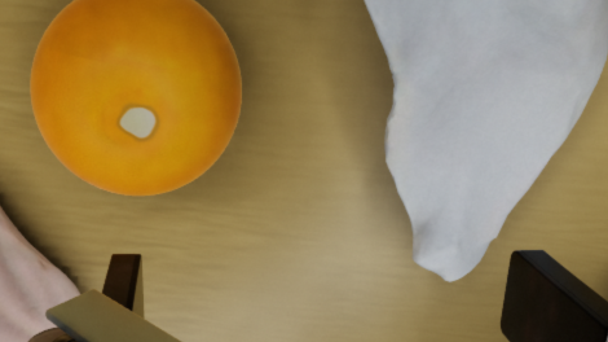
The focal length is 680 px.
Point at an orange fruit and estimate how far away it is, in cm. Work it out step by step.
Location: (152, 47)
Edges: (29, 88), (241, 88)
Size in pixels = 241 − 29 = 212 px
Physical size ≈ 7.0 cm
Depth = focal length × physical size ÷ size in pixels = 680 × 7.0 ÷ 212 = 22.5 cm
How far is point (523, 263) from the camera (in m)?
0.152
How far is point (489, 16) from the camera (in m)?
0.206
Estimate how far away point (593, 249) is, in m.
0.296
